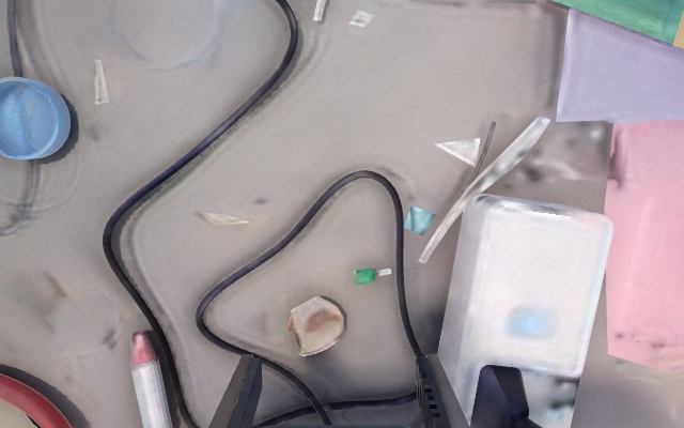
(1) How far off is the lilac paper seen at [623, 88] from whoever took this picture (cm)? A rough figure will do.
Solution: approx. 22 cm
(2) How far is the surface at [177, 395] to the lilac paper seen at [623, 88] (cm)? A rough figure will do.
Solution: approx. 24 cm
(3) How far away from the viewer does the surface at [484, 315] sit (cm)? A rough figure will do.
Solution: approx. 20 cm
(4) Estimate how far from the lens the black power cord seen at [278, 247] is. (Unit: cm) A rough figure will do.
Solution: approx. 22 cm
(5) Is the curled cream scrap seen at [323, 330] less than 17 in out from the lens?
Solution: yes
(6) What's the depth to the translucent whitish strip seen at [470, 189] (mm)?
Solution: approx. 219 mm
